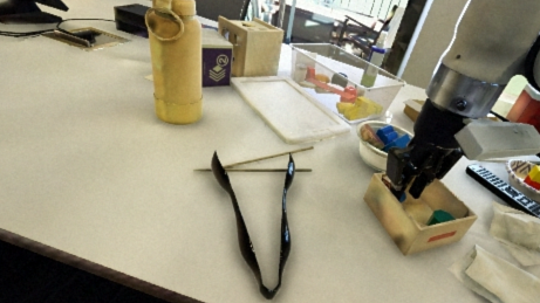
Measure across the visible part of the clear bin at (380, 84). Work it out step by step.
True span ≈ 32.9 cm
Edge pixels: (291, 57), (388, 107)
Apparent span = √((388 - 291)² + (107 - 57)²) = 109 px
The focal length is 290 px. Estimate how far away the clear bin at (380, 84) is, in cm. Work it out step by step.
Depth = focal length · true span / apparent span = 290 · 32.9 / 109 = 87.5 cm
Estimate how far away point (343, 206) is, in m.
0.522
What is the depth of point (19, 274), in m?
0.999
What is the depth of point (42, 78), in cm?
63.8
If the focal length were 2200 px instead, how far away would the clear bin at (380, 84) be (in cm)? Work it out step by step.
Depth = focal length · true span / apparent span = 2200 · 32.9 / 109 = 664.0 cm
